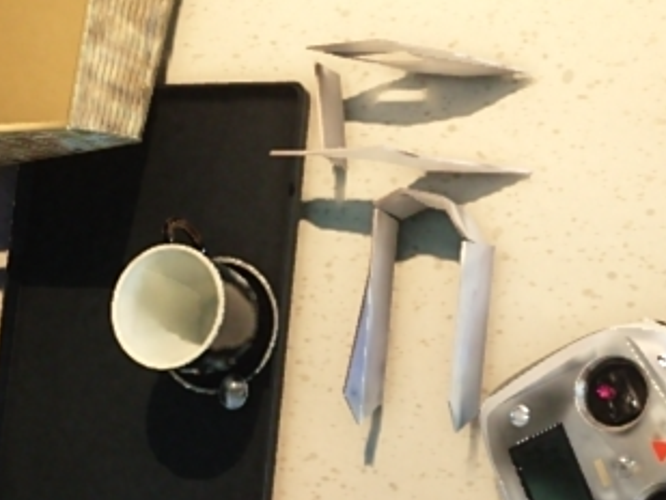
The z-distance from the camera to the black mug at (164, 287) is 4 feet.
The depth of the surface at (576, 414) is 4 feet.
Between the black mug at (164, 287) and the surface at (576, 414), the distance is 1 foot.
